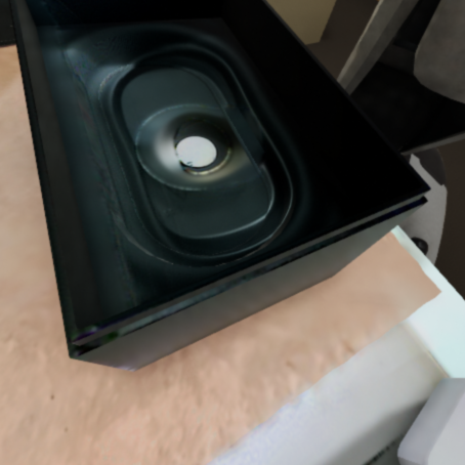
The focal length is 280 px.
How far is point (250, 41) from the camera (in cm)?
16.0
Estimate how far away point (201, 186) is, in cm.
13.7
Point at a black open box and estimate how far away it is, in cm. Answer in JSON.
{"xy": [251, 202], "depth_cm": 13.7}
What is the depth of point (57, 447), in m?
0.110
